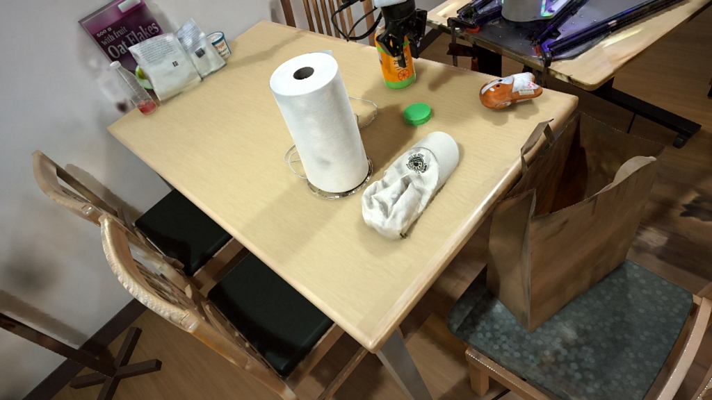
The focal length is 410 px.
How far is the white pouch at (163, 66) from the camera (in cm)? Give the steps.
Physical size ≈ 15.6 cm
Endpoints: (146, 77), (186, 54)
Apparent size = √((186 - 146)² + (77 - 54)²) = 46 px
Depth = focal length × physical size / apparent size = 410 × 15.6 / 46 = 139.0 cm
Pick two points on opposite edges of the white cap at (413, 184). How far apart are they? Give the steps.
Physical size ≈ 11.9 cm
Endpoints: (389, 167), (432, 197)
Apparent size = √((432 - 389)² + (197 - 167)²) = 52 px
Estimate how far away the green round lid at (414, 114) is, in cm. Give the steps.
Physical size ≈ 7.1 cm
Endpoints: (403, 114), (430, 114)
Apparent size = 430 - 403 = 27 px
Depth = focal length × physical size / apparent size = 410 × 7.1 / 27 = 107.8 cm
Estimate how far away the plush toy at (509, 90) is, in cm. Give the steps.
Physical size ≈ 6.4 cm
Endpoints: (506, 77), (513, 102)
Apparent size = √((513 - 506)² + (102 - 77)²) = 26 px
Depth = focal length × physical size / apparent size = 410 × 6.4 / 26 = 100.9 cm
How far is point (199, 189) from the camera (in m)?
1.112
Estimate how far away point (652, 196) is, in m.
1.604
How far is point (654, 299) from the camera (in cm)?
93.4
